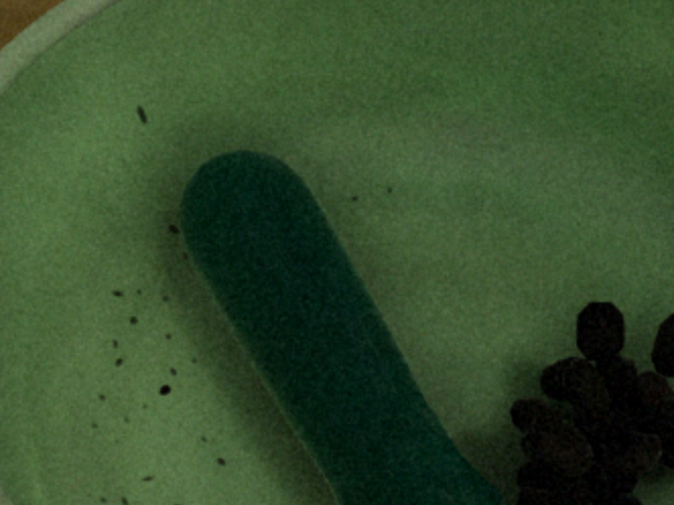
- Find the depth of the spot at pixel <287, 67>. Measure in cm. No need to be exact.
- approx. 22 centimetres
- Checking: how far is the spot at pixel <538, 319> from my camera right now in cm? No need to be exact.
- approx. 21 centimetres
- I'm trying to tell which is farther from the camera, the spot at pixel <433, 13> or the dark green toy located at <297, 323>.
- the spot at pixel <433, 13>
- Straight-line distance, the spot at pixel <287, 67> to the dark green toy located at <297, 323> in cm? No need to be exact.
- approx. 6 centimetres
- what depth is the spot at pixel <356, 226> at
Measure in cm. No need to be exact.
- approx. 23 centimetres
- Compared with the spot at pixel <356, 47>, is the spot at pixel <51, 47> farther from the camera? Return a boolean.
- false
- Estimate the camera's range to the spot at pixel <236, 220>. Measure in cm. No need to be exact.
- approx. 19 centimetres
